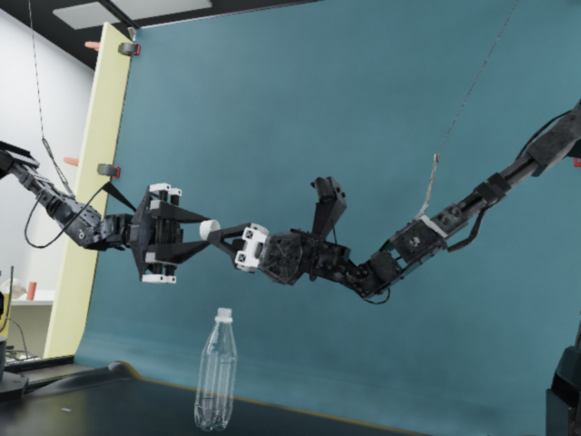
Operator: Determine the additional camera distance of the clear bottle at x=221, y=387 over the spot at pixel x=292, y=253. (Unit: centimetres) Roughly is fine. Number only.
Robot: 17
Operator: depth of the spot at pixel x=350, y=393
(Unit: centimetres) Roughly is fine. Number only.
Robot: 88
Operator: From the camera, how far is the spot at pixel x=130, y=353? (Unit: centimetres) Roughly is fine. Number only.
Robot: 109
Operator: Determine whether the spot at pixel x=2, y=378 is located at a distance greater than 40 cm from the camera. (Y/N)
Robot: Y
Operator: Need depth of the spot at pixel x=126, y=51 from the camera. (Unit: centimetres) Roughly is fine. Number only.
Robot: 129
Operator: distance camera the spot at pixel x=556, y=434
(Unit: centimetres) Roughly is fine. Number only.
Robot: 43
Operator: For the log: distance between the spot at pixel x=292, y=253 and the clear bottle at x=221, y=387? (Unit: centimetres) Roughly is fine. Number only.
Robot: 32
